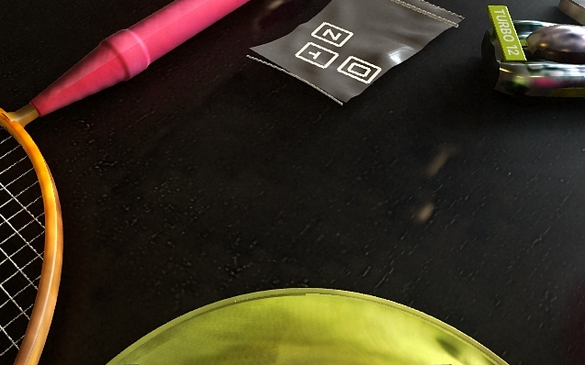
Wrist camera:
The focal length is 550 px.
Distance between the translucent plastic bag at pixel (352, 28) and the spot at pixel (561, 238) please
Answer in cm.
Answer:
around 18.1 centimeters
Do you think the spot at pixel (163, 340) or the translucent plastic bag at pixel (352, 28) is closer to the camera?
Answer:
the spot at pixel (163, 340)
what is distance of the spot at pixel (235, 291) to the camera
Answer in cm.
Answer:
around 23.9 centimeters
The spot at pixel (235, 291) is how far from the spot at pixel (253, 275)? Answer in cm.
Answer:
around 1.1 centimeters
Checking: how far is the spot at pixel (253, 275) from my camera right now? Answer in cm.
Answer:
around 24.4 centimeters
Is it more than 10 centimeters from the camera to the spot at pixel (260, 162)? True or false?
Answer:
true
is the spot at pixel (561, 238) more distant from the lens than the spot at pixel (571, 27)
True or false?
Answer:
false
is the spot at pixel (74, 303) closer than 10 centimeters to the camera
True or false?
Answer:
false
